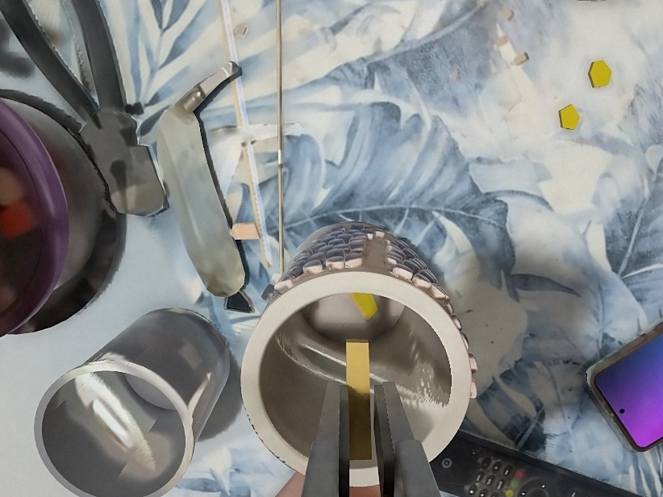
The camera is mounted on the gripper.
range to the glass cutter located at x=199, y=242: 0.33 m
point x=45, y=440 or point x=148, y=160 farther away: Point x=148, y=160
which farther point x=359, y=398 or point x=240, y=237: Point x=240, y=237
